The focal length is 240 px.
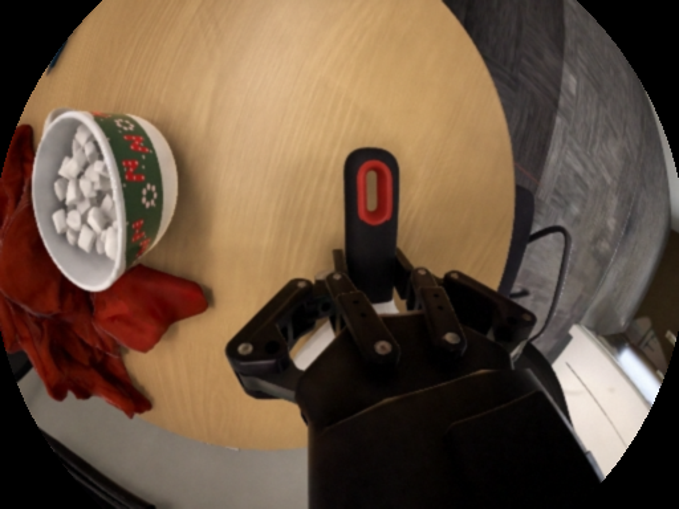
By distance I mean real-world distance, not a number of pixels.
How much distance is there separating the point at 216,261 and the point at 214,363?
155 mm

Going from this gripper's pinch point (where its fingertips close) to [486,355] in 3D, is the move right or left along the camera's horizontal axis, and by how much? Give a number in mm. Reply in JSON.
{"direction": "right", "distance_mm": 35}

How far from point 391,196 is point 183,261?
19.3cm

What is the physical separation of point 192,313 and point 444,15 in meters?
0.36

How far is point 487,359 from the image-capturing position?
2.73 inches

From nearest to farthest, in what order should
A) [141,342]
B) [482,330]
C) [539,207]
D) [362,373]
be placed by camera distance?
[362,373]
[482,330]
[141,342]
[539,207]

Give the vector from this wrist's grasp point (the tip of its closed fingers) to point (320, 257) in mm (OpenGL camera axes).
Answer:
(-35, 1, -35)

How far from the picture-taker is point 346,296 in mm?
99

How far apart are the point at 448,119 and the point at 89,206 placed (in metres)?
0.29

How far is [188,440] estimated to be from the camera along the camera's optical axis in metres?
0.78

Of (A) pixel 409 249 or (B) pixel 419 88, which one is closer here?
(B) pixel 419 88

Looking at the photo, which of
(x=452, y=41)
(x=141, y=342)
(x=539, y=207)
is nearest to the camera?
(x=452, y=41)

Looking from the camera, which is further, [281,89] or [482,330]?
[281,89]

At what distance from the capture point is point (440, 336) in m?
0.08

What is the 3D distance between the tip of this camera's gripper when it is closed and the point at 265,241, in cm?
8.6

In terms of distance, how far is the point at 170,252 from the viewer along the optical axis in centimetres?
19.0

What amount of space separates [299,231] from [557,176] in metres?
1.50

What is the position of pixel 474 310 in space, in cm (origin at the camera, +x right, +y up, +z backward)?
(7.0, -3.0, -11.0)

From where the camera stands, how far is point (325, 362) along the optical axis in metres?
0.07

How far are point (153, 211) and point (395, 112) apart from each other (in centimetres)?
18.6

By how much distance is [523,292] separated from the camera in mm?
1219

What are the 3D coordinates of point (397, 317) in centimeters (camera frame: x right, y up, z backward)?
(2.4, -2.6, -9.6)

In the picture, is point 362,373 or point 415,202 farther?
point 415,202

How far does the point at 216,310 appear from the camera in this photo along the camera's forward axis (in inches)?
8.74

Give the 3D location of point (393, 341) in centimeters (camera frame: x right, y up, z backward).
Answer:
(1.8, -2.9, -7.5)

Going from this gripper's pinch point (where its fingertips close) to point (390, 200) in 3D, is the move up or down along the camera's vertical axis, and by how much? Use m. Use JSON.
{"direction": "up", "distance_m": 0.036}

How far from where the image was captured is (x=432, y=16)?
0.12 metres
